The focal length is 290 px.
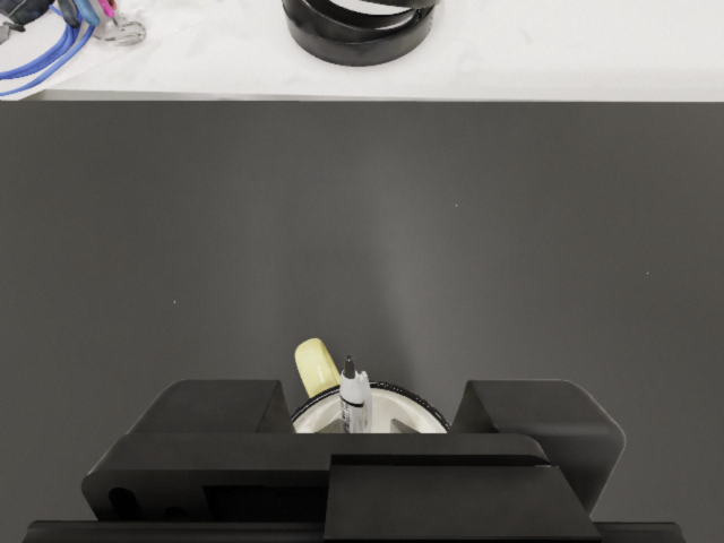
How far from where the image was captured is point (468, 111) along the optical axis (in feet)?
1.020

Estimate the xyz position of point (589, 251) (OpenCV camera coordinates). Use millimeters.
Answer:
(199, -17, 257)

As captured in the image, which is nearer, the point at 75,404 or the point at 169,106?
the point at 75,404

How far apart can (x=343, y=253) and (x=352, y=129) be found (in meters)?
0.139

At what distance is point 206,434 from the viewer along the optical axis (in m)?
0.040

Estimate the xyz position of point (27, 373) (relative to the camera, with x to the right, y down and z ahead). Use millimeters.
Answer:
(-255, 78, 224)

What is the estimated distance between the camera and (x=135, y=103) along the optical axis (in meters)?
0.315

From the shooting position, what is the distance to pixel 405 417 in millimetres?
204

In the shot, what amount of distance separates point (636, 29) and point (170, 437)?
617mm

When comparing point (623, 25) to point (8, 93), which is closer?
point (8, 93)

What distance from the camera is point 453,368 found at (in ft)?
0.739

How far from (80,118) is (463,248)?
41.2 centimetres

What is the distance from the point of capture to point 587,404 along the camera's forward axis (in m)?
0.046

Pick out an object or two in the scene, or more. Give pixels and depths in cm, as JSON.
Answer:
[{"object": "pen", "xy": [361, 413], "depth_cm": 13.3}, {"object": "black hoops", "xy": [330, 52], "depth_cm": 35.1}]

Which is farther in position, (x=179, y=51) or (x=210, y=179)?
(x=179, y=51)

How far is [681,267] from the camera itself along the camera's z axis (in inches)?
9.94

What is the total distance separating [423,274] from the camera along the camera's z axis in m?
0.251

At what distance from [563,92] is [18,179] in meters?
0.586
